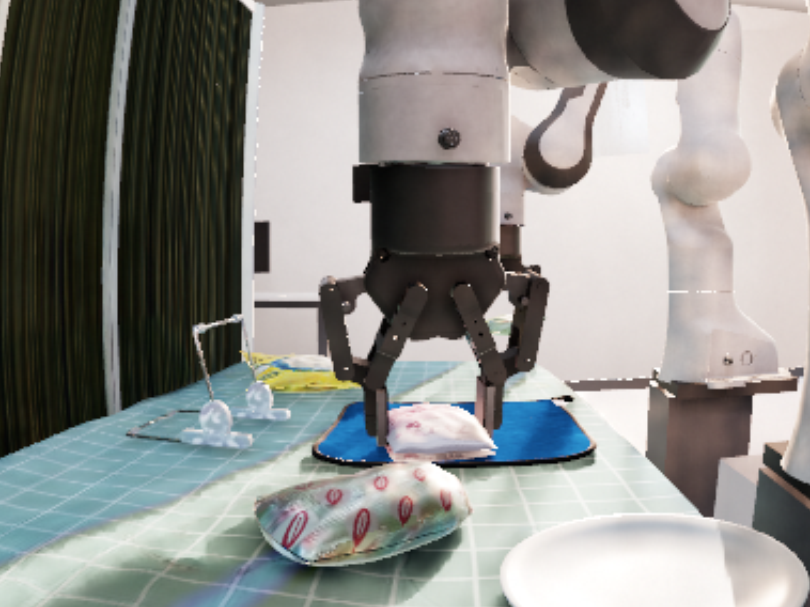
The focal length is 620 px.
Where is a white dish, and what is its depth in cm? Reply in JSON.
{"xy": [753, 597], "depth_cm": 26.8}
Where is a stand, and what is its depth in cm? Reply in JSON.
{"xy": [219, 417], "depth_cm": 63.1}
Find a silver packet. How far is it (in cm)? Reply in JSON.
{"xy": [381, 503], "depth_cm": 38.5}
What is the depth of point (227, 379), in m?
1.075
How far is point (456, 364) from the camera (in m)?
1.267
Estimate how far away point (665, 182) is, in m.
0.934
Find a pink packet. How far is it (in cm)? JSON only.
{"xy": [411, 443], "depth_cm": 33.5}
